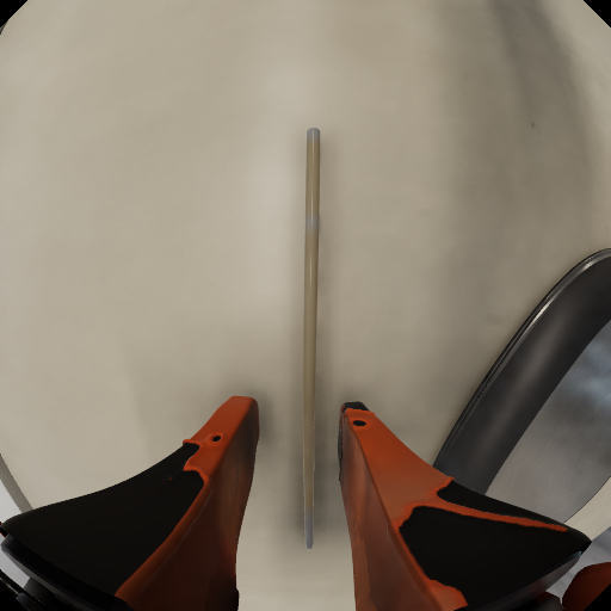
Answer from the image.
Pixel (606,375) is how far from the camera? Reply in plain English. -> The distance from the camera to pixel (606,375) comes out to 88 mm.
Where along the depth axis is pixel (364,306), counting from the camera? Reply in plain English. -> The depth at pixel (364,306) is 99 mm.
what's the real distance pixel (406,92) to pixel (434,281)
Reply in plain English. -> Taking depth into account, pixel (406,92) and pixel (434,281) are 74 mm apart.
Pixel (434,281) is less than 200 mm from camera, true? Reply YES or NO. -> YES
